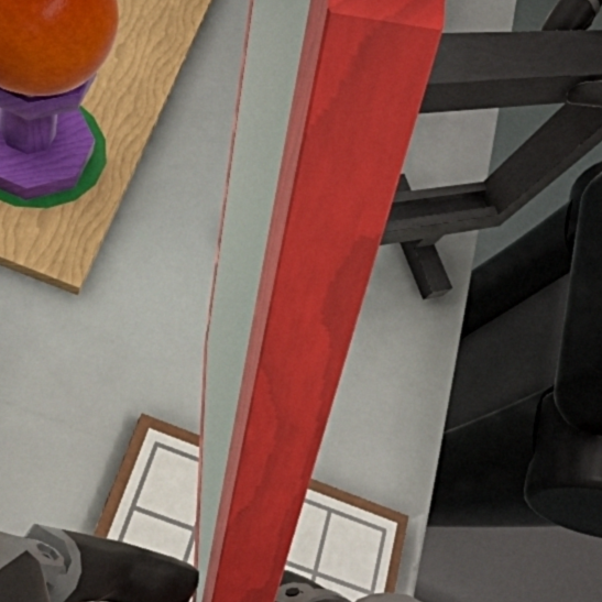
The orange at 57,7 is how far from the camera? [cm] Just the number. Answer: 27.6
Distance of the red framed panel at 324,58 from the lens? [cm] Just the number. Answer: 6.2
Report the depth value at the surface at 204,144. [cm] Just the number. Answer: 44.1
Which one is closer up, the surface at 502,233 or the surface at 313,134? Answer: surface at 313,134
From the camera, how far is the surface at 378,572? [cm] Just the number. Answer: 35.5
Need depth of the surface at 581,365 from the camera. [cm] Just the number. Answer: 55.6
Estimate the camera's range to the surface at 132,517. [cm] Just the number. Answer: 32.4
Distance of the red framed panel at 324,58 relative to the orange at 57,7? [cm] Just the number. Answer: 25.3
